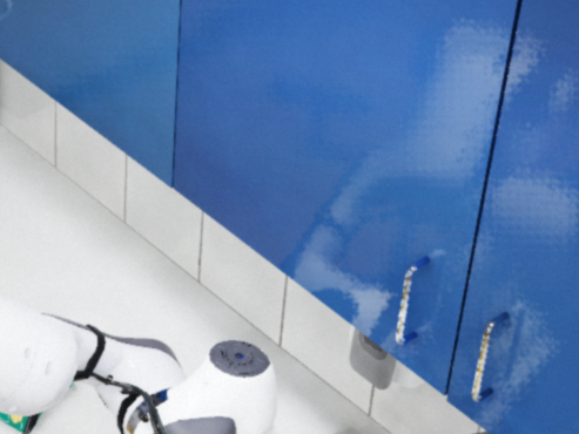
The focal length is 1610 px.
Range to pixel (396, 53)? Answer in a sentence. The camera is 1.56 m from pixel (396, 53).
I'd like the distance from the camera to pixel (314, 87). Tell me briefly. Looks like 1.67 m.
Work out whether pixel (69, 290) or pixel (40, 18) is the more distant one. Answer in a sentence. Pixel (69, 290) is deeper.
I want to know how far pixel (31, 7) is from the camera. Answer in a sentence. I'd say 2.04 m.
